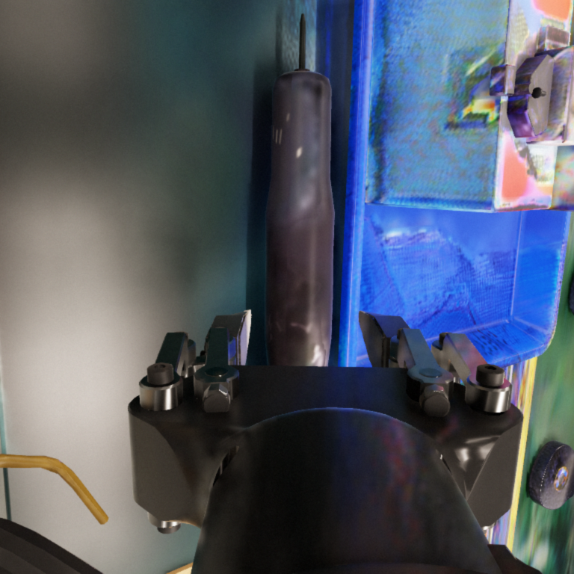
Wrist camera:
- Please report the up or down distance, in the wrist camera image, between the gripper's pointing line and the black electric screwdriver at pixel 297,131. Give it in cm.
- It's 8.4 cm up.
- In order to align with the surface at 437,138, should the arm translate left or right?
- I'm going with right.
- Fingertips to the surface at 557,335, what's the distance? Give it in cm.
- Roughly 38.9 cm.
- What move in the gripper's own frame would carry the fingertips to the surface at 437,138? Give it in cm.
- Move the gripper 7.2 cm right, 8.2 cm up and 5.5 cm forward.
